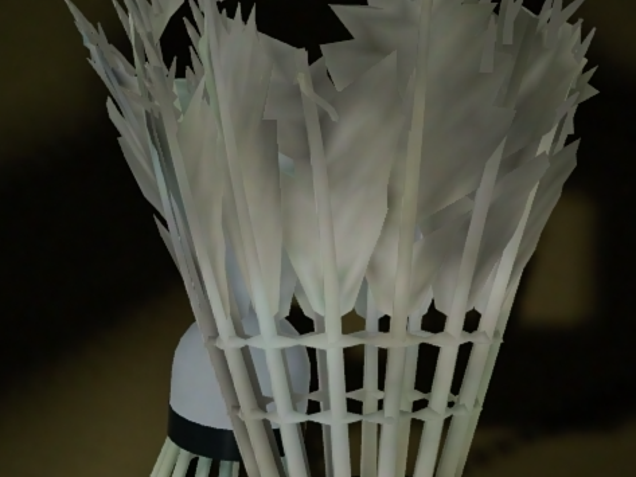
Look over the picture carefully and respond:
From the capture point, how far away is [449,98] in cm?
8.0

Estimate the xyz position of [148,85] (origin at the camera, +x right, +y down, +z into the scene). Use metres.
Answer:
(-0.017, -0.016, 0.089)

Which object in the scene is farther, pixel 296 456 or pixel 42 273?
pixel 42 273

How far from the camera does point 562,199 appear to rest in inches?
5.95

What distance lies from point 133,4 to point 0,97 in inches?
2.87

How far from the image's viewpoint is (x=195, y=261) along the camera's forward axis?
0.336ft

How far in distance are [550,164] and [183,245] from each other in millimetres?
42

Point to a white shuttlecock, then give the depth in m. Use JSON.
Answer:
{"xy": [445, 96], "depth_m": 0.080}

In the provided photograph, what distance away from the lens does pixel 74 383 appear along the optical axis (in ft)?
0.590

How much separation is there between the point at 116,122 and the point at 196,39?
0.058ft

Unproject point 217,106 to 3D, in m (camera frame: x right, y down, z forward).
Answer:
(-0.010, -0.013, 0.088)

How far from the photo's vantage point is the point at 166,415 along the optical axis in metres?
0.180

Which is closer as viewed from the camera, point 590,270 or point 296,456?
point 296,456

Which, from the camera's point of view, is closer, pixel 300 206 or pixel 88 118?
pixel 300 206

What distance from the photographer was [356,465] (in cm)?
17.9

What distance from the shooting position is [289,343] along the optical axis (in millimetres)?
86

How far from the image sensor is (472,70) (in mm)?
80
